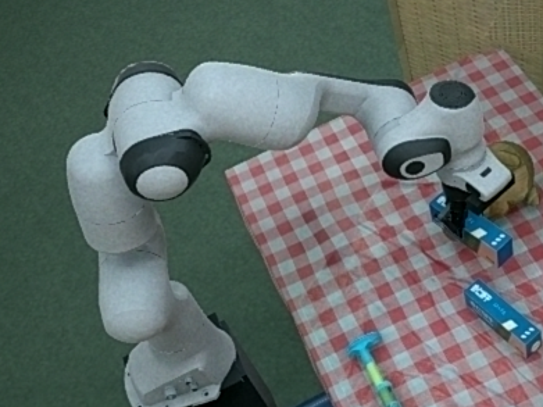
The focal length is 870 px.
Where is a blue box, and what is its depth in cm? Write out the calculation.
Position in the image: (520, 329)
Opposite edges: (468, 287), (538, 349)
Size in pixels = sqrt((538 - 468)**2 + (349 - 287)**2) = 94 px
Actual size ~ 17.0 cm
Distance = focal length * actual size / size in pixels = 870 * 17.0 / 94 = 157.3 cm
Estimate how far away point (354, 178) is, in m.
1.92
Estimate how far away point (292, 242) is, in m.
1.84
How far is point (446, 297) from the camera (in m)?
1.69
